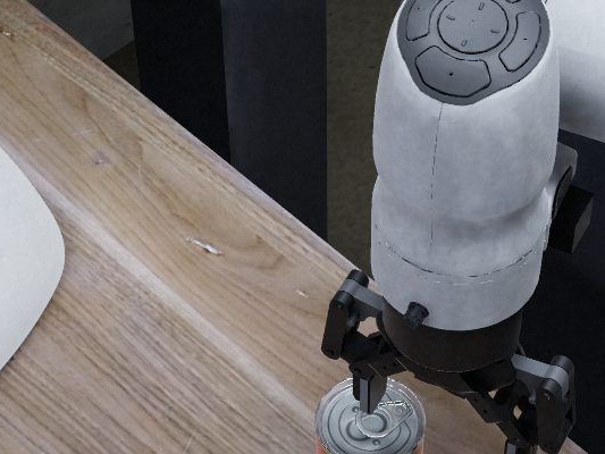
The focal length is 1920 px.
Of the spot at column 585, row 43 and the spot at column 220, row 47, the one nearer the lens is the spot at column 585, row 43.
From the lens, the spot at column 366, row 118 is about 2.63 metres away.
Along the camera's viewing axis, the spot at column 73, row 403 is 1.30 metres out.
The nearer to the camera, of the spot at column 201, row 195 and the spot at column 73, row 11, is the spot at column 201, row 195.
The camera is separated from the spot at column 275, row 309 by 1.35 metres.
